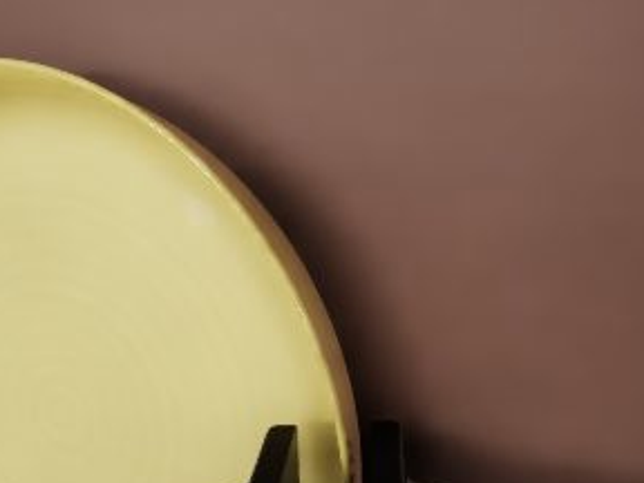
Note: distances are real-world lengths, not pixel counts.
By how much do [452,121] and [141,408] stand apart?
10.7cm

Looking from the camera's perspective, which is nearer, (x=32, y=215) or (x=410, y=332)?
(x=410, y=332)

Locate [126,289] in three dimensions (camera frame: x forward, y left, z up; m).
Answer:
(0.184, 0.048, -0.012)

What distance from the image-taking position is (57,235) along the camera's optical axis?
190 mm

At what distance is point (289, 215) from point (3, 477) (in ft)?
0.398

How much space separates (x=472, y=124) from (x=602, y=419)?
0.064m

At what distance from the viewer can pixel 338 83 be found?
6.04 inches

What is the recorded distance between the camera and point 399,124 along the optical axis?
0.149 meters

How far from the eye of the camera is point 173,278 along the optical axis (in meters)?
0.177

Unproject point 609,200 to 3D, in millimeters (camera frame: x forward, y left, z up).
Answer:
(133, -55, 8)

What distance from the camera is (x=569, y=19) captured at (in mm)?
131

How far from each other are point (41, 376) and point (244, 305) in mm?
69

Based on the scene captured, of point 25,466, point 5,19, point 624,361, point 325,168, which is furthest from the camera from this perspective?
point 25,466

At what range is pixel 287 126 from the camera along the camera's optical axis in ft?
0.527

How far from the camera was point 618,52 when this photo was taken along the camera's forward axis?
128mm

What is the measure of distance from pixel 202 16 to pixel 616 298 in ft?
0.354

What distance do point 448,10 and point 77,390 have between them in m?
0.135

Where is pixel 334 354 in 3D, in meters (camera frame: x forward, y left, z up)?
(0.152, -0.003, -0.024)

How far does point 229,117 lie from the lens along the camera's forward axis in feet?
0.546

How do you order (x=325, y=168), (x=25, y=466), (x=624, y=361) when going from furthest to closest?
1. (x=25, y=466)
2. (x=325, y=168)
3. (x=624, y=361)

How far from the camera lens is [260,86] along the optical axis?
162mm

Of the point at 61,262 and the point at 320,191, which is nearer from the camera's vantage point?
the point at 320,191
